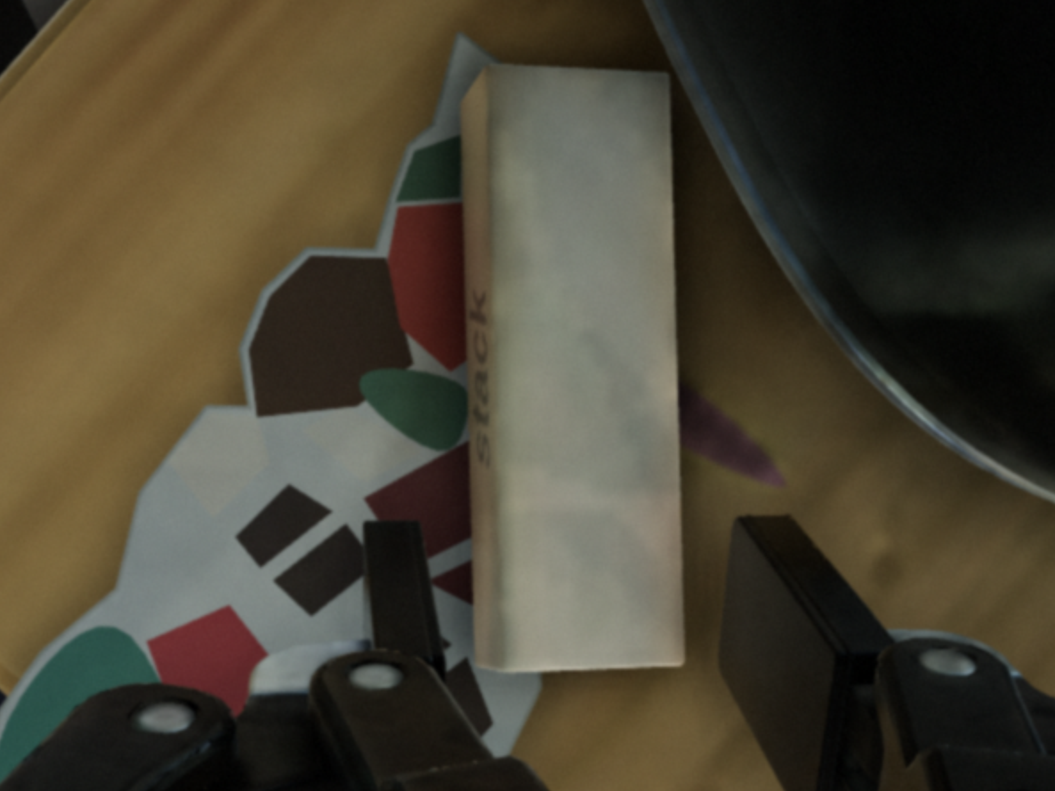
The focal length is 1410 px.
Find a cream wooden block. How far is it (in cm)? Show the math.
Location: (561, 326)
Edges: (564, 67), (579, 669)
Span in the image = √((579 - 564)² + (669 - 67)²) = 602 px
Physical span ≈ 7.5 cm
Depth = focal length × physical span / span in the image = 1410 × 7.5 / 602 = 17.6 cm
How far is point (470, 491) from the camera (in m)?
0.186
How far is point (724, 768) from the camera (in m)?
0.193
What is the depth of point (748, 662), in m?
0.165
